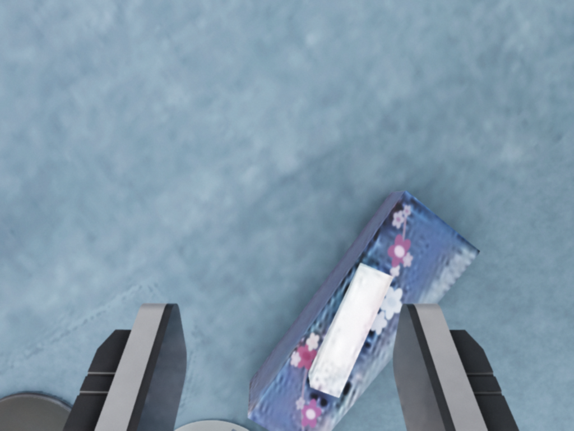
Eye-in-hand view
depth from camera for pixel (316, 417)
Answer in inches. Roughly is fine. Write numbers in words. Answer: twelve inches
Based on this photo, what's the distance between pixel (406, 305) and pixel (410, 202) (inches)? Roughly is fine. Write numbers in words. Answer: seven inches
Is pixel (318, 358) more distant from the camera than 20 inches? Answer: no
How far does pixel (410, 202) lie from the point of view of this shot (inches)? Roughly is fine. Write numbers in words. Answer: ten inches
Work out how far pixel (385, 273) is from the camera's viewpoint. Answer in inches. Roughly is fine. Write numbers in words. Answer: eleven inches
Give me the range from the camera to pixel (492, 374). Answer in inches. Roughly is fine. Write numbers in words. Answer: four inches
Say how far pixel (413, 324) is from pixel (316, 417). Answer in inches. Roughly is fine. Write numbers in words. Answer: nine inches
